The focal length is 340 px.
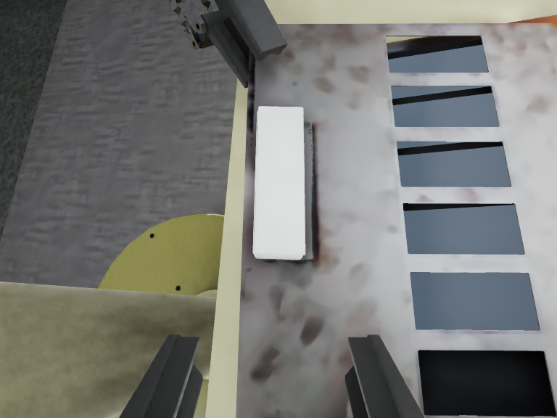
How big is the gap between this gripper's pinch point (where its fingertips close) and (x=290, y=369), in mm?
72

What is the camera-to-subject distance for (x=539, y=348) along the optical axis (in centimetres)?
20.0

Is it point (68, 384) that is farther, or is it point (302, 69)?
point (68, 384)

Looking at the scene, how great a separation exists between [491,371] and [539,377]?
0.027 m

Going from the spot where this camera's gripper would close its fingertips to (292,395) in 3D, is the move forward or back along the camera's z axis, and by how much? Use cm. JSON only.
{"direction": "forward", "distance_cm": 5.7}

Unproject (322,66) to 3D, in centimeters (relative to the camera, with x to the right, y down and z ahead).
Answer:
(3.4, -10.9, 25.8)

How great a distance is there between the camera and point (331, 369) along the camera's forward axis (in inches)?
7.81

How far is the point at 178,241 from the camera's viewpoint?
0.858 meters

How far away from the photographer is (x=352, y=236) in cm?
22.1

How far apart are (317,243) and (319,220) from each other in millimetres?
16

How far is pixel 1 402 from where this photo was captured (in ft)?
0.795

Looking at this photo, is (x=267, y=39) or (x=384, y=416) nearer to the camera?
(x=384, y=416)

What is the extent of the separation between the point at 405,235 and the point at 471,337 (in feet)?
0.232

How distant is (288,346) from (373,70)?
8.12 inches

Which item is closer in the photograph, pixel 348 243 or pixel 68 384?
pixel 348 243

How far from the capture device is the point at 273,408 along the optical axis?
0.633 ft

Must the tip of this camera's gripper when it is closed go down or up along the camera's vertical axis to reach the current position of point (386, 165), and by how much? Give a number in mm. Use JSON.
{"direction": "up", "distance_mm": 88}

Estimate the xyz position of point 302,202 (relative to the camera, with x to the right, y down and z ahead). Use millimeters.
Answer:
(15, -4, 205)

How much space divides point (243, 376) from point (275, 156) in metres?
0.134

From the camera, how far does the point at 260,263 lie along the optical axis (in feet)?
0.709

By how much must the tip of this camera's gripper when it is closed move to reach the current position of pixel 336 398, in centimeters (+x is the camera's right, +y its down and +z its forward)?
(3.5, 5.2, 5.6)

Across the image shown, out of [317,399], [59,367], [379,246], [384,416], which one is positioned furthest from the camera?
[59,367]

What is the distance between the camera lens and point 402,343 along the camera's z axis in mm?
202

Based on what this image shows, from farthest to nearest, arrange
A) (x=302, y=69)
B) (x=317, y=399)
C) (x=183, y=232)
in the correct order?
(x=183, y=232) → (x=302, y=69) → (x=317, y=399)

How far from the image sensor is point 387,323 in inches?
8.08

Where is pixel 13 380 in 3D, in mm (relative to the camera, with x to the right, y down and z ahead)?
(-197, 127, 250)

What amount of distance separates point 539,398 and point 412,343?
0.089 metres
